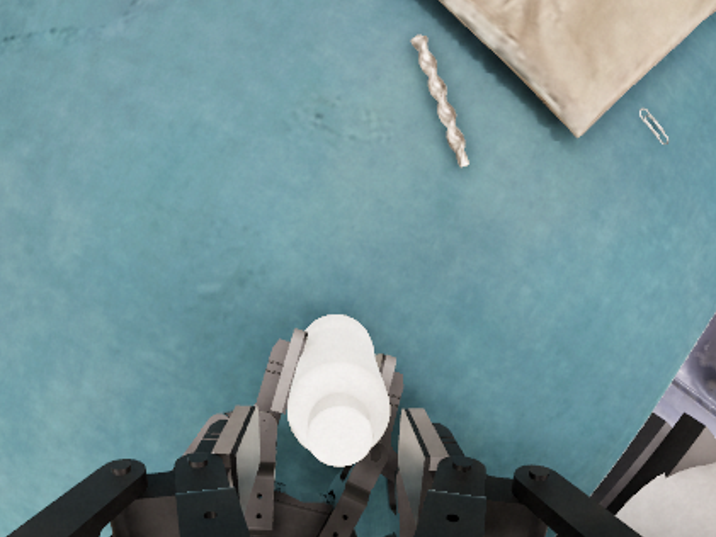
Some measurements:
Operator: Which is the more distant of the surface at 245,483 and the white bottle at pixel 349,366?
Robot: the white bottle at pixel 349,366
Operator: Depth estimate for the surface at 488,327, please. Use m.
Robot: 0.269 m
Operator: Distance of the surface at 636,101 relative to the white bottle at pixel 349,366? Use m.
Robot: 0.255 m
